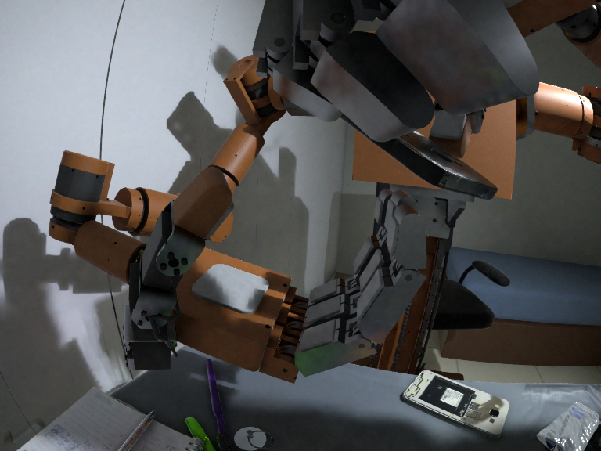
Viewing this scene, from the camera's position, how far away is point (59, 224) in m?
0.252

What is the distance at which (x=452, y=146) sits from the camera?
6.47 inches

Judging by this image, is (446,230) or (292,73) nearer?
(292,73)

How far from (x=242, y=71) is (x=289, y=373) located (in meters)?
0.566

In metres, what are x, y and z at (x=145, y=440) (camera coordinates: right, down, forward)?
(-0.152, 0.211, 0.191)

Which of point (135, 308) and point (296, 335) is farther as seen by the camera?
point (296, 335)

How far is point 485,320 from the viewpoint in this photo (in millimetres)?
849

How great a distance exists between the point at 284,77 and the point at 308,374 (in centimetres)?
21.0

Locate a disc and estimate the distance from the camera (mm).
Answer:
[255,436], 236 mm

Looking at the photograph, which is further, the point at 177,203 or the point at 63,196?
the point at 63,196

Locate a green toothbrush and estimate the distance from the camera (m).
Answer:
[196,432], 0.226 m

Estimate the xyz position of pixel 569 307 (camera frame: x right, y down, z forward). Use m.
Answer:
(1.556, 0.474, 1.051)

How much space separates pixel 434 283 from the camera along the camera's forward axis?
693 millimetres

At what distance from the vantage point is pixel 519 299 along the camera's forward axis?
1188 millimetres

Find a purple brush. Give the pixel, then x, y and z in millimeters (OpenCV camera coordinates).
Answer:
(215,400), at (-101, 207, 279)

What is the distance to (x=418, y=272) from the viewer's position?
0.172 meters

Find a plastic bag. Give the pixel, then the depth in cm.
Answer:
(545, 430), 18.4 cm

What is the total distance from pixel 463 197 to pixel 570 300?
1496 mm

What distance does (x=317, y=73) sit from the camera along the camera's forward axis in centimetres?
9.1

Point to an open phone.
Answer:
(461, 402)

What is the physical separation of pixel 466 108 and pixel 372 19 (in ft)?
0.123

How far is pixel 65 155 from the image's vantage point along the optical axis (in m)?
0.242

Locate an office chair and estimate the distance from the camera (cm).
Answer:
[456,296], 102.4 cm
